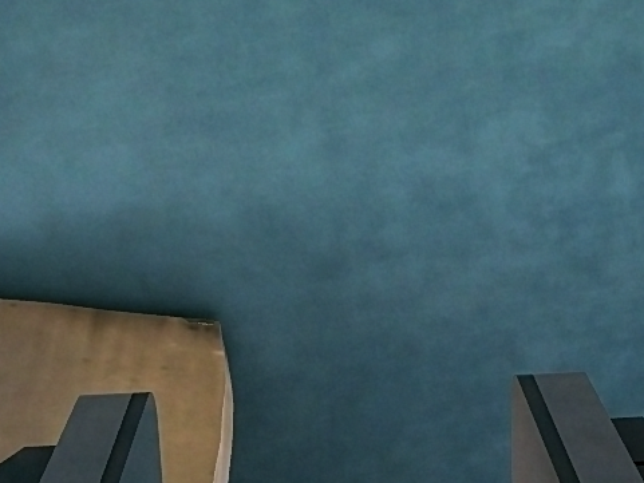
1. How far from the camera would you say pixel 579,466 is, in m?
0.129 m or so.
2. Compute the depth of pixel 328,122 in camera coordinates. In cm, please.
I'd say 41.8 cm.
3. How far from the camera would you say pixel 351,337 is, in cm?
Roughly 46.2 cm.
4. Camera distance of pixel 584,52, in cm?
It's roughly 40.5 cm from the lens.
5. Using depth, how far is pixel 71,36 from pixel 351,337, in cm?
That's roughly 12.2 cm.
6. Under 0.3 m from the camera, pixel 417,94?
no
